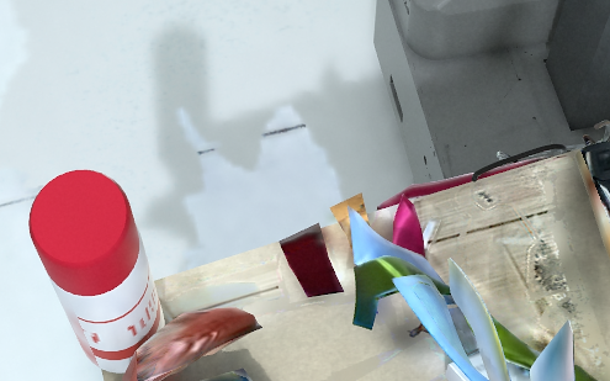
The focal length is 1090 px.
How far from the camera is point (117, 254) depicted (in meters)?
0.659

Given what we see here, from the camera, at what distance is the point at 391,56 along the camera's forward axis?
5.423 ft

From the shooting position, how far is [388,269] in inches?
28.33

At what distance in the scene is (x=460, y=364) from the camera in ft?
2.106

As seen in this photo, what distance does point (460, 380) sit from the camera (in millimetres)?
759

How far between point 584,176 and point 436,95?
0.685 meters

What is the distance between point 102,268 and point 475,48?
97.8 cm

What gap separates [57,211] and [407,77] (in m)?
0.962

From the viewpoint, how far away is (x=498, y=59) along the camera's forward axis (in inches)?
60.57

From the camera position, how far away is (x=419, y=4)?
4.781ft

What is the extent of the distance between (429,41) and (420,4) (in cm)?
6.7

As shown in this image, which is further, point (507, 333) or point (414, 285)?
point (507, 333)

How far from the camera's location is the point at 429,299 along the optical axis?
0.695 metres

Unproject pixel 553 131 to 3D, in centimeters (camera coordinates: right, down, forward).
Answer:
(34.0, -8.1, 148.4)

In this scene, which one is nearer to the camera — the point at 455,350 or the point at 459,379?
the point at 455,350

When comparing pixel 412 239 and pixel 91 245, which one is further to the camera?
pixel 412 239

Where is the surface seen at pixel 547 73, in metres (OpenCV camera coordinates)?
(0.341, -0.165, 1.530)

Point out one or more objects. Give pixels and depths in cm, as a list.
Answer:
- spray can (68, 243): 65.5 cm
- light blue curved strip (433, 308): 68.9 cm
